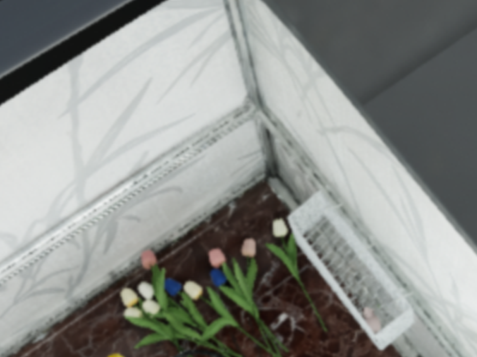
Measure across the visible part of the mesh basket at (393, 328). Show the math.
Actual size ≈ 36.2 cm
Edges: (303, 202), (403, 331)
Size in the image = √((403 − 303)² + (331 − 202)²) = 163 px
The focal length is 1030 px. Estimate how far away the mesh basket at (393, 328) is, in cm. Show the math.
Distance from the camera = focal length × actual size ÷ size in the image = 1030 × 36.2 ÷ 163 = 228.7 cm
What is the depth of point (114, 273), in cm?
263.5
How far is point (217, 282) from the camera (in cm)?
258.0
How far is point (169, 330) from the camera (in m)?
2.537
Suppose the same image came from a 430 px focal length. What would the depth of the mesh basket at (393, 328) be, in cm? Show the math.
Distance from the camera = focal length × actual size ÷ size in the image = 430 × 36.2 ÷ 163 = 95.5 cm
